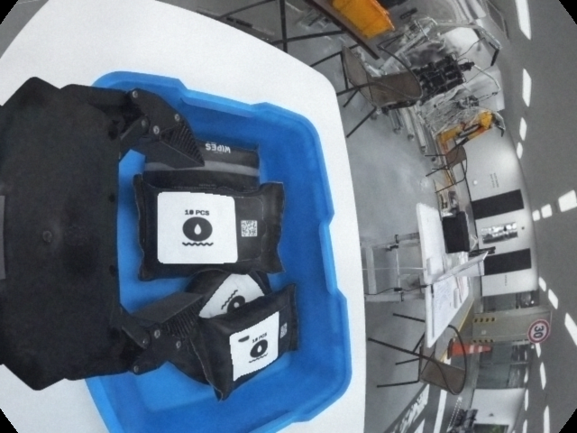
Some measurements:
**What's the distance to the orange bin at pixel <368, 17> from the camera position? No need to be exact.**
around 0.76 metres

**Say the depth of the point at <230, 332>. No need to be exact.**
around 0.17 metres

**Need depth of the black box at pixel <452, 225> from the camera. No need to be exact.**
around 1.00 metres

